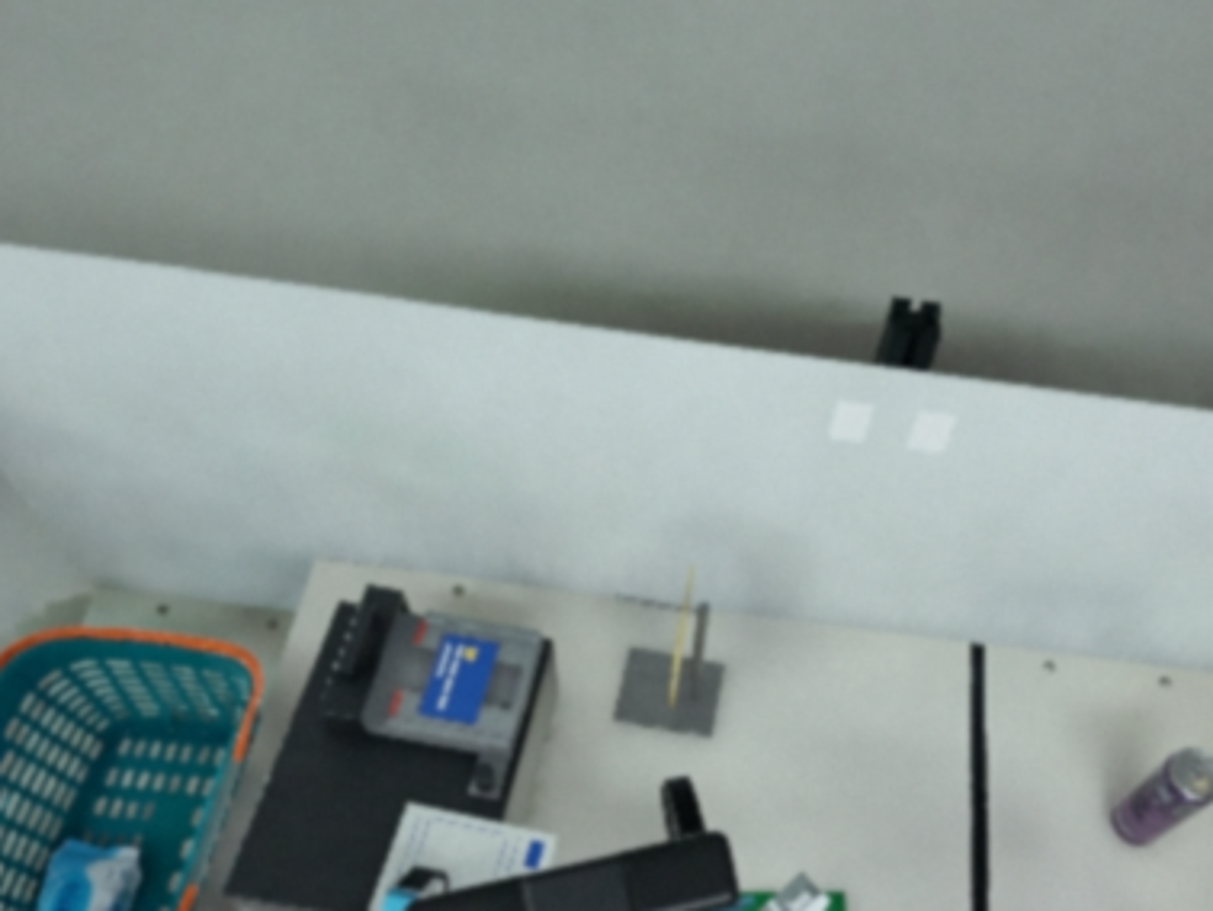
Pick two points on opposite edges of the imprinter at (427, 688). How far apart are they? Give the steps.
True size ≈ 17.4 cm
Endpoints: (337, 660), (522, 718)
Size in the image = √((522 − 337)² + (718 − 660)²) = 194 px
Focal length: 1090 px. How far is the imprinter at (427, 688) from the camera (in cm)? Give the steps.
Depth = focal length × true size ÷ size in the image = 1090 × 17.4 ÷ 194 = 97.8 cm
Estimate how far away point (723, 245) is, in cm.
191.3
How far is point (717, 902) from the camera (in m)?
0.409
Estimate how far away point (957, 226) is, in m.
1.830
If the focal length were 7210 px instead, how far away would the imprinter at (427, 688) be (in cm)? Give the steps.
Depth = focal length × true size ÷ size in the image = 7210 × 17.4 ÷ 194 = 646.7 cm
